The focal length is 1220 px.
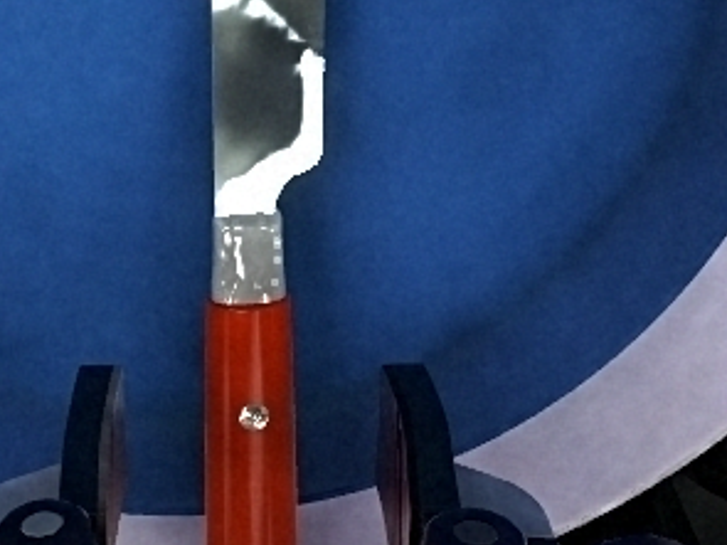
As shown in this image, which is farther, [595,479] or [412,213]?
[595,479]

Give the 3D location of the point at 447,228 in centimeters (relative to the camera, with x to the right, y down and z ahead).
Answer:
(1.4, -0.8, 21.5)

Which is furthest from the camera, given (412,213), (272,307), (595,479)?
(595,479)

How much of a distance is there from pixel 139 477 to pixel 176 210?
0.168ft

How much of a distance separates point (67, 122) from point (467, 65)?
66 millimetres

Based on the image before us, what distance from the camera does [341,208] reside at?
21.1 centimetres

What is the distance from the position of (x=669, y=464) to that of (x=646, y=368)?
1.8cm

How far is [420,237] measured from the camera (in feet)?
0.71

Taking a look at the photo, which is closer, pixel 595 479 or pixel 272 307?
pixel 272 307

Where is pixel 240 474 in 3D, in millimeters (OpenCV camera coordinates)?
(-21, 34, 203)

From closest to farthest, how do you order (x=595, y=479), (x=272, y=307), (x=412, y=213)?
(x=272, y=307) → (x=412, y=213) → (x=595, y=479)

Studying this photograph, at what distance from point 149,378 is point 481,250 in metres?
0.07

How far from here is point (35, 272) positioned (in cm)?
21.1

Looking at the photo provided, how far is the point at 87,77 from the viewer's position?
19.2cm

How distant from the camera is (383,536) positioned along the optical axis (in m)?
0.24

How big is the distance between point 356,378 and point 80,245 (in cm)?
5.8

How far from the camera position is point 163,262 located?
213 millimetres

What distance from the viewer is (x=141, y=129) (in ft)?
0.65

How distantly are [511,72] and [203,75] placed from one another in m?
0.05

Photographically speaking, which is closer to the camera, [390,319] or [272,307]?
[272,307]

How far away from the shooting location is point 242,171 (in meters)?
0.18

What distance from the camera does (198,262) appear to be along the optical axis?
214 millimetres

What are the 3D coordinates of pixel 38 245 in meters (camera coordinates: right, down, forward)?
(-0.057, -0.005, 0.208)
